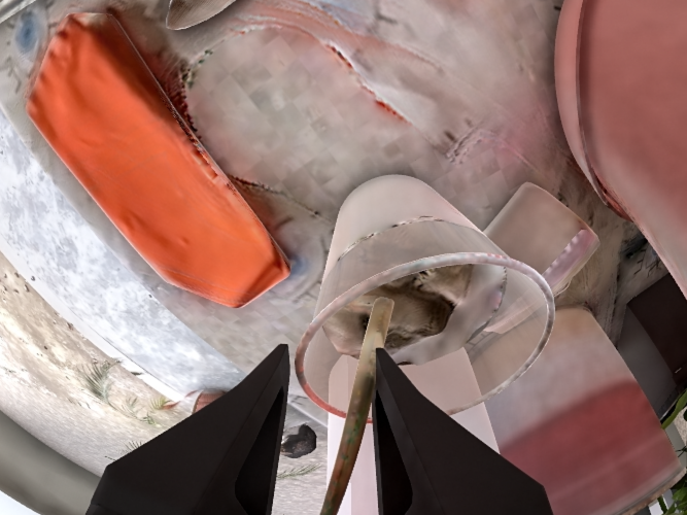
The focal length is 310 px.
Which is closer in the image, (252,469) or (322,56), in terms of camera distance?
(252,469)

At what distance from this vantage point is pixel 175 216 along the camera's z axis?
6.09 inches

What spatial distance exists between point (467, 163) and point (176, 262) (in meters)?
0.181

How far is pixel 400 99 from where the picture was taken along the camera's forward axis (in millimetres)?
144

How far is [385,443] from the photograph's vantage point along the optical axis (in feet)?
0.280

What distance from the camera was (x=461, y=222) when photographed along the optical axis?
0.349 feet

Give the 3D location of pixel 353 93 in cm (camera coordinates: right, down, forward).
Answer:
(0.5, -8.2, 14.2)

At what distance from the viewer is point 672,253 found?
7.8cm

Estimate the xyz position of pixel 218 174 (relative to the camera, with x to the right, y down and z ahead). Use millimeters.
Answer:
(-67, -44, 155)

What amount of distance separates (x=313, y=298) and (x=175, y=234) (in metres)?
0.102

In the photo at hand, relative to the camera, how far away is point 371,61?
13.3cm

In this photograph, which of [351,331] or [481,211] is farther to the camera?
[481,211]

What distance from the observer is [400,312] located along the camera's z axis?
0.427 feet

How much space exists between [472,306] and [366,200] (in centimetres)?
6.8

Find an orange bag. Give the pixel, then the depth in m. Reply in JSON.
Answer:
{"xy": [94, 74], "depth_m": 0.106}

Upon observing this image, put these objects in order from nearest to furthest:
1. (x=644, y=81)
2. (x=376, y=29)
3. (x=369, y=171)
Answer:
(x=644, y=81), (x=376, y=29), (x=369, y=171)

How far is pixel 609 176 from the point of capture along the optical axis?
0.119 metres

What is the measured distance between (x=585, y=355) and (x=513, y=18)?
239mm
